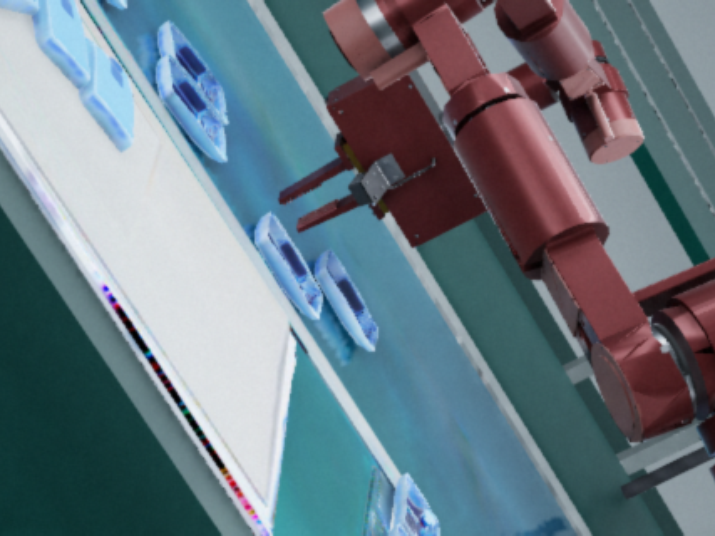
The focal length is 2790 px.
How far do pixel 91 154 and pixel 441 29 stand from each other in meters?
0.30

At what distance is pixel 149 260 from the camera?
2238mm

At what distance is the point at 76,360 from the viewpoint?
4.20 metres

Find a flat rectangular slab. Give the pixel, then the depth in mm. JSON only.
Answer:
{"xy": [124, 226], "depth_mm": 2220}

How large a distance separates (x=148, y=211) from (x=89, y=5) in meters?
0.27

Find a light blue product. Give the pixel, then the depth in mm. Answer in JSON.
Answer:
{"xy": [64, 15], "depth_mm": 2277}

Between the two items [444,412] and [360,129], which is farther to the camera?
[444,412]

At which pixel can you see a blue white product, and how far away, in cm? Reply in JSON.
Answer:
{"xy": [300, 282], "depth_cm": 267.4}

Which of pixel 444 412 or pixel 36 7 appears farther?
pixel 444 412

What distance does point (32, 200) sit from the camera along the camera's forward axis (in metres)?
2.14

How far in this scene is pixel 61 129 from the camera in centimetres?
219.0

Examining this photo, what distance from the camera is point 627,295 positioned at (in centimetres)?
205.8

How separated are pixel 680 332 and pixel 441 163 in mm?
585

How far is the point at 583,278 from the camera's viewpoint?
6.784 ft

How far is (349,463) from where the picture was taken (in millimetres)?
2553

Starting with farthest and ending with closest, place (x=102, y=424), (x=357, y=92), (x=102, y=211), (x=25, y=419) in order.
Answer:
1. (x=102, y=424)
2. (x=25, y=419)
3. (x=357, y=92)
4. (x=102, y=211)

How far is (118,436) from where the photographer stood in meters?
4.21

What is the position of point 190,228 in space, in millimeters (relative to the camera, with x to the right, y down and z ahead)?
(-142, -33, 2375)

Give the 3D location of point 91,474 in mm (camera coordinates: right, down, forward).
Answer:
(-385, 299, 4042)

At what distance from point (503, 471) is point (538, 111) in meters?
1.01
